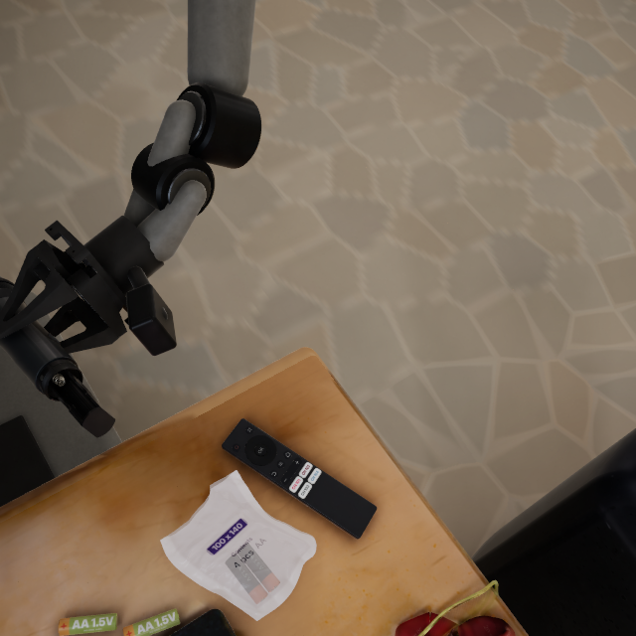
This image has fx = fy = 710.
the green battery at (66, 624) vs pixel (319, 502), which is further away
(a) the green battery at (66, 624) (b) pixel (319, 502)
(b) pixel (319, 502)
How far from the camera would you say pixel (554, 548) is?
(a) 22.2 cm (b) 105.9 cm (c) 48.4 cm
(b) 105.9 cm
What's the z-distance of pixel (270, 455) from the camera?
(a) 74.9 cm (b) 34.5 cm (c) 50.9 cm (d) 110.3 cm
(a) 74.9 cm
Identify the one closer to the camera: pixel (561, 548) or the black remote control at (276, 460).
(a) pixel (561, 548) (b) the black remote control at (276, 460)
(b) the black remote control at (276, 460)
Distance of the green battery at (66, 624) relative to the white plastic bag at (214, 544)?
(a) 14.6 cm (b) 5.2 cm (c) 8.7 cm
(a) 14.6 cm
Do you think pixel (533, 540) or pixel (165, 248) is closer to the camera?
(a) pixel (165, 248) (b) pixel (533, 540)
(a) pixel (165, 248)
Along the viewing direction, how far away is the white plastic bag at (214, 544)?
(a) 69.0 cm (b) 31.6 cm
(a) 69.0 cm
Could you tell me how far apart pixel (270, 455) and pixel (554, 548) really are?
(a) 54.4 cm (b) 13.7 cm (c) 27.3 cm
(a) 54.4 cm
